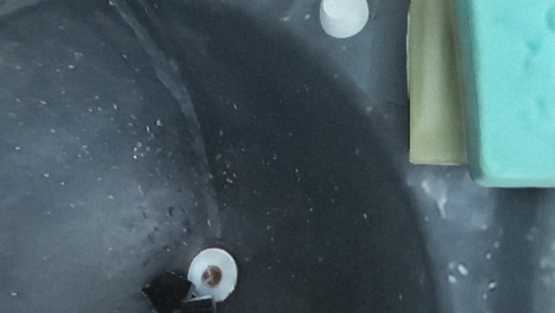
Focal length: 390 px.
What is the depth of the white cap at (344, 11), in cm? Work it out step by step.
Real size ≈ 2.5 cm
Edges: (319, 11), (368, 11)
Apparent size = 368 - 319 = 49 px
Depth = focal length * real size / apparent size = 390 * 2.5 / 49 = 19.9 cm
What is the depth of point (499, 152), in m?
0.13
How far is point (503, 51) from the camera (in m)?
0.13
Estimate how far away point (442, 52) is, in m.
0.17
